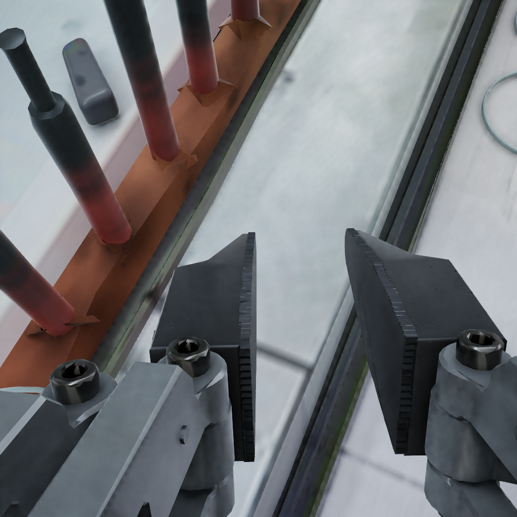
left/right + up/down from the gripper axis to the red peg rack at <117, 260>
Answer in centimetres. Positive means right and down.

-7.9, +6.3

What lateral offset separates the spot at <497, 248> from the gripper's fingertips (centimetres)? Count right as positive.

+19.9

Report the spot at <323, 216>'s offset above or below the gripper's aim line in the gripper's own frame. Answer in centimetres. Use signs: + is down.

+5.8

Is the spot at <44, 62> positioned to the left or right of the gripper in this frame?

left

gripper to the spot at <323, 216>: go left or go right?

right

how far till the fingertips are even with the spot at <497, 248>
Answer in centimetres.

34.7

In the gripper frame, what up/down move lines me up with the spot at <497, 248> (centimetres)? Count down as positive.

+14.7

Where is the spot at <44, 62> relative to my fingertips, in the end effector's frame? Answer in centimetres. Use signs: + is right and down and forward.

-14.6, -1.7, +25.7

